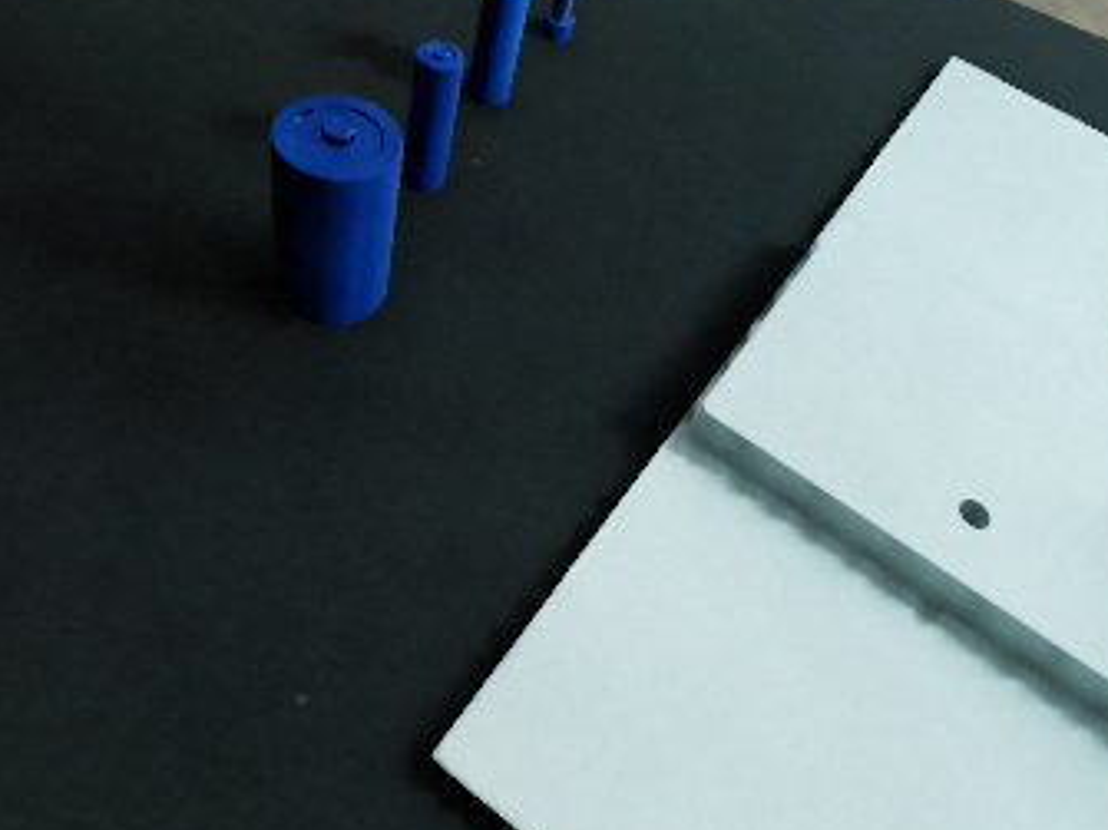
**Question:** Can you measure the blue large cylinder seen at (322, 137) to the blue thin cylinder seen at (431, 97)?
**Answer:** approximately 5.8 cm

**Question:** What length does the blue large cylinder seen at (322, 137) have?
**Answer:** approximately 6.6 cm

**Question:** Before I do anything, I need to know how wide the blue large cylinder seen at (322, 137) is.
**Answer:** approximately 3.3 cm

